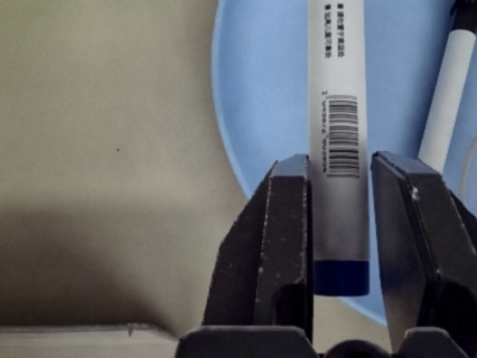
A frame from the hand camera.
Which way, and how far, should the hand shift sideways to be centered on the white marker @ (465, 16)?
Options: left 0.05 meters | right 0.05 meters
right 0.05 meters
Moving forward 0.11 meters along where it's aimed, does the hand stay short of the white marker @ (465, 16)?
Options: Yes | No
No
